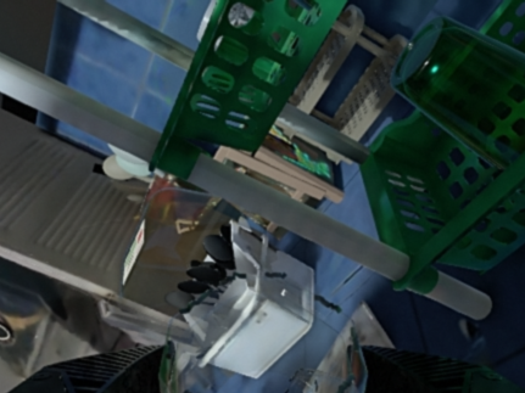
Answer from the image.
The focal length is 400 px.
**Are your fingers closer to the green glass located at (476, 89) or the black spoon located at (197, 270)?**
green glass

